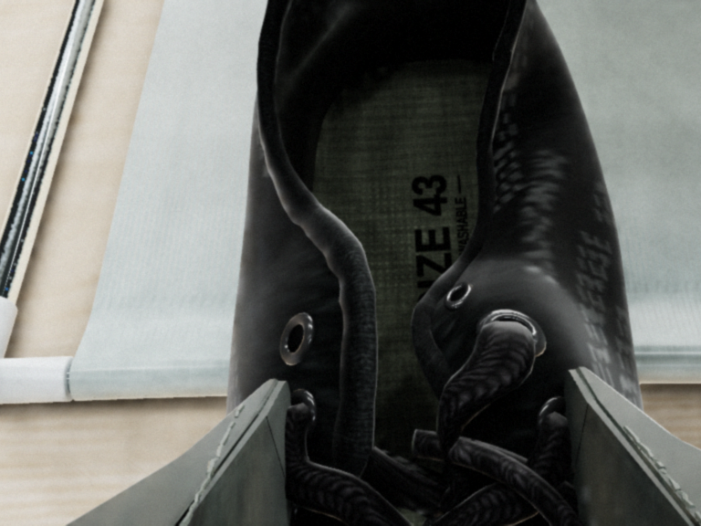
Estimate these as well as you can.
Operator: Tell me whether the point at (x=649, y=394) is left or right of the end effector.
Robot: right
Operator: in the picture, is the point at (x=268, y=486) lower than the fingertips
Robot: yes
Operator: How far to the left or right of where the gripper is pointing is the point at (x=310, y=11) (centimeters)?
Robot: 2.2 left
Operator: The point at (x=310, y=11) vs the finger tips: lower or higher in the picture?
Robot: higher
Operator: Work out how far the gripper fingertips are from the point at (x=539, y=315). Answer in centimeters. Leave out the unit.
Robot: 2.2
